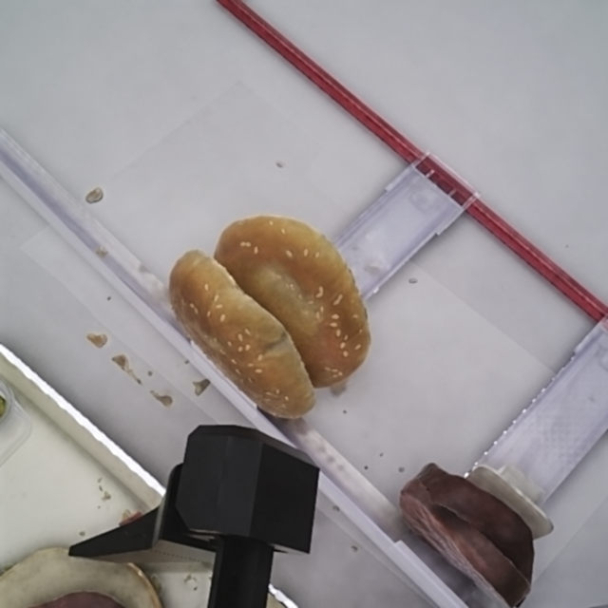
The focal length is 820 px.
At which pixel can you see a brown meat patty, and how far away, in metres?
(483,554), 0.334 metres

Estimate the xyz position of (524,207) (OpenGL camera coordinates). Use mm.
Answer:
(124, 54, -461)

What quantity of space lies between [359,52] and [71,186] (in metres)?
0.187

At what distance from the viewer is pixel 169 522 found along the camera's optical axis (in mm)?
297

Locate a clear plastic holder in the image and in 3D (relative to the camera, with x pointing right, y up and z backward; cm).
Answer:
(379, 254), at (4.0, 2.7, -44.0)

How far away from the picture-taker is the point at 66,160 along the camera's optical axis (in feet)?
1.500

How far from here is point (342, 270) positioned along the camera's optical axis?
0.358 m

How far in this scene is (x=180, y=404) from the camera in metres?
0.411

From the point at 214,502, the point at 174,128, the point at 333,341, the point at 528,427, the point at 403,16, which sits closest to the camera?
the point at 214,502

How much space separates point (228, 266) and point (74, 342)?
0.329 ft

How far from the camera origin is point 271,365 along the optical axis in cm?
33.7

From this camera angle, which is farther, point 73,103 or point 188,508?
point 73,103

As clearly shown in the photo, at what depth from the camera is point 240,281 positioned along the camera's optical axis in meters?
0.372

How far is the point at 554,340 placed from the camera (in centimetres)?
43.3

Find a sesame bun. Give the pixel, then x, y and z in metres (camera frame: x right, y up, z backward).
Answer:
[258,365], at (-0.019, -0.025, -0.338)

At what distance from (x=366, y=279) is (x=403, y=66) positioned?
0.143 meters

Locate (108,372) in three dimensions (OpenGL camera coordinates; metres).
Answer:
(-0.098, -0.035, -0.415)

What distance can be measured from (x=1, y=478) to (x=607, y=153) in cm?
37.2

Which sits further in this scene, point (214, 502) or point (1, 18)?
point (1, 18)

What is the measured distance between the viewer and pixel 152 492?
376 mm
